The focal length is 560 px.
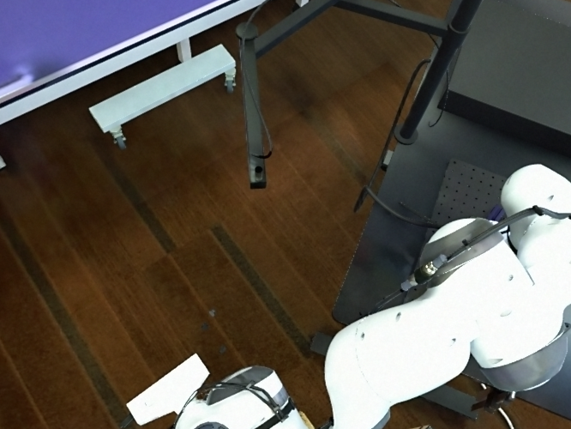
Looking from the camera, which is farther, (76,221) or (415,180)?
(76,221)

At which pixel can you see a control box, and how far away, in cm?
(566, 71), 143.4 cm

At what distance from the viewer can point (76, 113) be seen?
2.276 m

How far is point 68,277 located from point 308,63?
4.300ft

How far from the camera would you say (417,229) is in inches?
52.08

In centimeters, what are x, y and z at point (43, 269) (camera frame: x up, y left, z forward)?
(-19.2, 84.6, 202.2)

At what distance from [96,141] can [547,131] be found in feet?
5.390

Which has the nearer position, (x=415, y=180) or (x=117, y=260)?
(x=415, y=180)

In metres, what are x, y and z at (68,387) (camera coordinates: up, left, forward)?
(-0.558, 0.701, 1.877)

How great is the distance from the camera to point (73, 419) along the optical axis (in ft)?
6.041

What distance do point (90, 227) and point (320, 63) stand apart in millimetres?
1181

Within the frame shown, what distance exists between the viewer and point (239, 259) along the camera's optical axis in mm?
2083

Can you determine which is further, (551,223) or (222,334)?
(222,334)

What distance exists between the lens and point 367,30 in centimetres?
255.5

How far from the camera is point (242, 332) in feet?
6.498

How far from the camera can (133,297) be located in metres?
2.004

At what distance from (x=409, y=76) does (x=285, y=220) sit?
0.902m

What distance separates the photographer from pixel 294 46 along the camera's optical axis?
2487 mm
